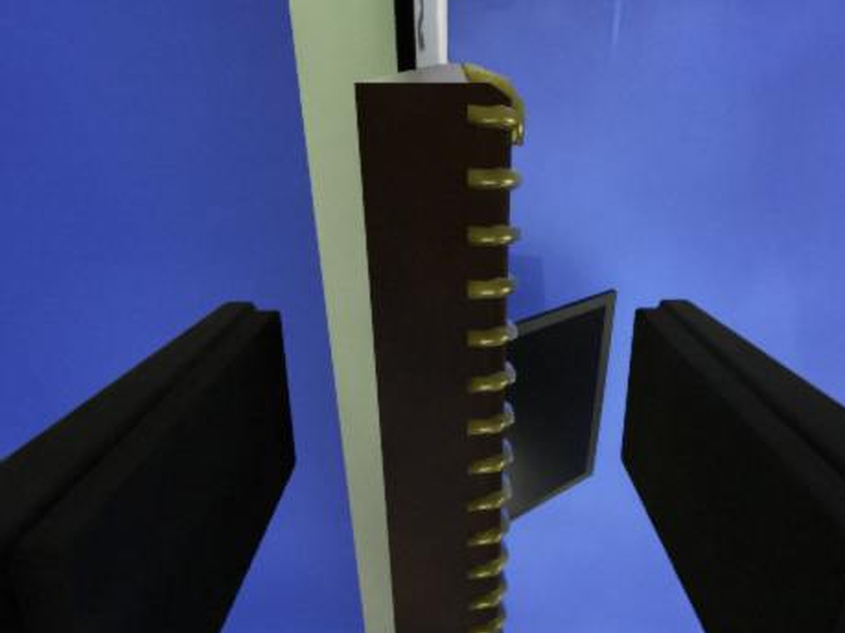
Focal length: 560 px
<question>What left-right shift would put the TCP in line with the point at <411, 24>? Answer in cm.</question>
<answer>left 0.8 cm</answer>
<question>How much farther forward along the approach axis is the point at <411, 24> than the fingertips? Answer in cm.</question>
<answer>5.2 cm</answer>
<question>Up or down, going by the wrist camera, to point the end effector at the point at <411, 24>?</question>
<answer>up</answer>
